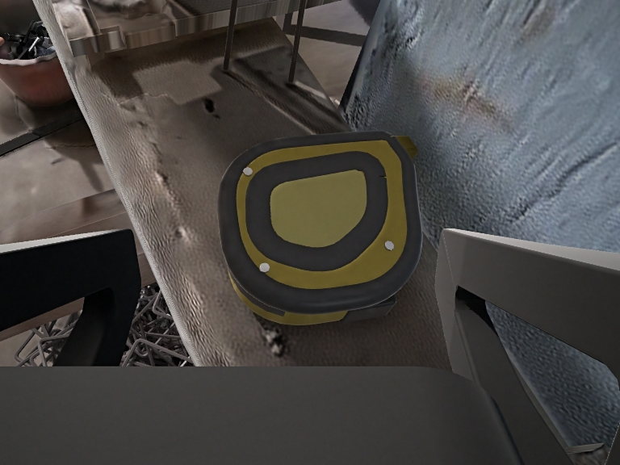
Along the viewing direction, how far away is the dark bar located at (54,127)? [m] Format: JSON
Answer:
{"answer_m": 1.306}
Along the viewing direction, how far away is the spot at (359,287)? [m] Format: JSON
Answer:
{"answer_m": 0.168}
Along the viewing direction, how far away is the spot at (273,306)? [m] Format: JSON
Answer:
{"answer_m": 0.166}
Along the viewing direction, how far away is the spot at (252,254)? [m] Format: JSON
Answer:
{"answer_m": 0.168}
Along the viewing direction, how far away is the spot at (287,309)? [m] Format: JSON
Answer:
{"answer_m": 0.165}
